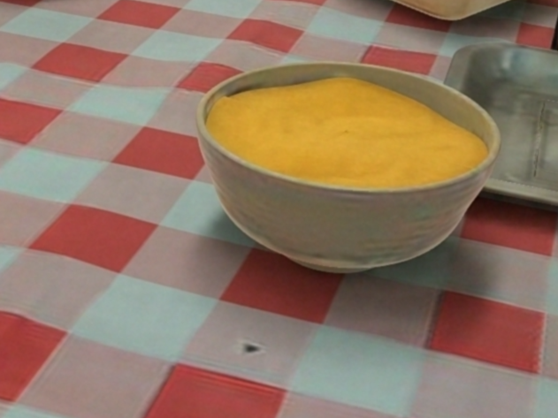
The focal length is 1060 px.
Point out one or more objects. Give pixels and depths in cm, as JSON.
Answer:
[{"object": "beige bowl", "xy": [352, 232], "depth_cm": 37.5}]

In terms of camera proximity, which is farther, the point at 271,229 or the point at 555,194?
the point at 555,194

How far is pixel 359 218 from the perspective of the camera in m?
0.369

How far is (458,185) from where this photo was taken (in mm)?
374

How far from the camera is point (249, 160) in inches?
15.50

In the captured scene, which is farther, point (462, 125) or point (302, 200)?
point (462, 125)

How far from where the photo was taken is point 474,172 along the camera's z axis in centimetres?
37.9

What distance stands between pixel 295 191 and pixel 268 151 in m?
0.039

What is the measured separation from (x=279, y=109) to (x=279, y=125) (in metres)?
0.015

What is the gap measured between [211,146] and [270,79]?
77 millimetres

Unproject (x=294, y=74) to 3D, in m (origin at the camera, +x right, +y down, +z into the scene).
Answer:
(0.007, -0.058, 0.458)

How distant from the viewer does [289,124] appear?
0.425 metres

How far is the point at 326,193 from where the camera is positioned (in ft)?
1.193

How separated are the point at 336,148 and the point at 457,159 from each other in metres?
0.046

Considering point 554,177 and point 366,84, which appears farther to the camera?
point 554,177

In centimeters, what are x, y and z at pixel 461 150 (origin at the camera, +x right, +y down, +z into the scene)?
(7.0, -2.2, 40.6)

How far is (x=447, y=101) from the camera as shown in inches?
17.43

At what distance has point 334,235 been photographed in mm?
377
